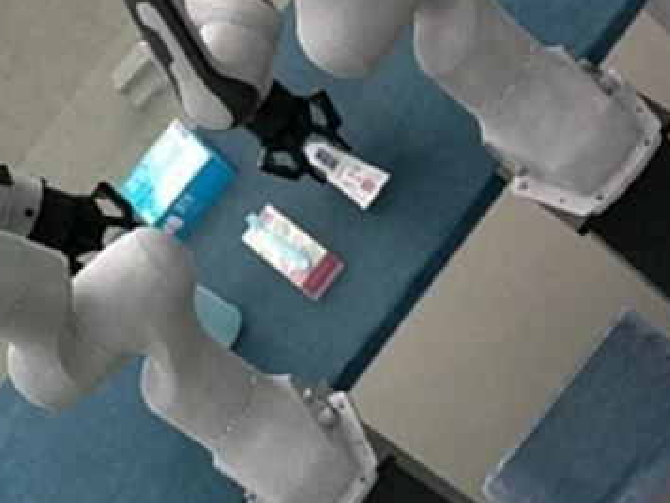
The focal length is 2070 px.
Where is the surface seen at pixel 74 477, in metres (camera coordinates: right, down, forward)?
(-0.361, 0.314, 2.861)

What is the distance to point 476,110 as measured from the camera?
240.1 centimetres

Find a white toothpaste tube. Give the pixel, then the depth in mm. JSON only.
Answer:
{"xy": [370, 178], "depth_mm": 2697}

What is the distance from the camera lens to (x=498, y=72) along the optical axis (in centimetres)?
235.5

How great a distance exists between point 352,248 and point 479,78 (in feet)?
1.339

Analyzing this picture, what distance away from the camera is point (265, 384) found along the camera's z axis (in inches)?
95.42

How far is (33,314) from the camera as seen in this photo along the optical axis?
7.121 feet

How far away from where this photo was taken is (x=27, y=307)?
2158 mm

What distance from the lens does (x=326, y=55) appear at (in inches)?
89.17

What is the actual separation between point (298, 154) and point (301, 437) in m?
0.477

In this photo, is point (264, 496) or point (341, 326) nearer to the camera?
point (264, 496)

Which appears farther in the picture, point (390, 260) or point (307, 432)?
point (390, 260)

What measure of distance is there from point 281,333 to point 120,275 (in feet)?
1.531

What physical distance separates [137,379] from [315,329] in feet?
1.165

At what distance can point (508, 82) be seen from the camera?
2.364 meters

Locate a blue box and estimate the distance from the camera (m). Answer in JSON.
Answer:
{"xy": [195, 176], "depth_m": 2.983}

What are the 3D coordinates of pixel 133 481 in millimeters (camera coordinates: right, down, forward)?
(-269, 307, 2751)

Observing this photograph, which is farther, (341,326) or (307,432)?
(341,326)

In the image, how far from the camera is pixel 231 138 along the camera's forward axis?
3.064 m
